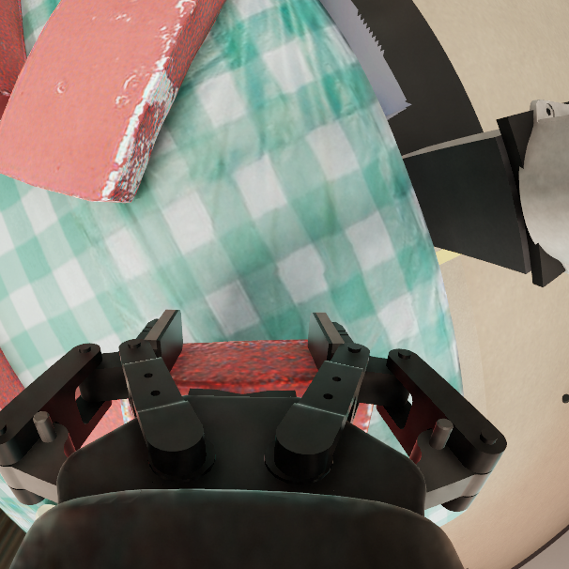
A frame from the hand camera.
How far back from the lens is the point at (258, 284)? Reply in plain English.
The camera is separated from the point at (258, 284) by 23.4 centimeters.
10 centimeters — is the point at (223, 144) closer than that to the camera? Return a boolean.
false
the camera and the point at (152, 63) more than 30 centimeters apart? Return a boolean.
false
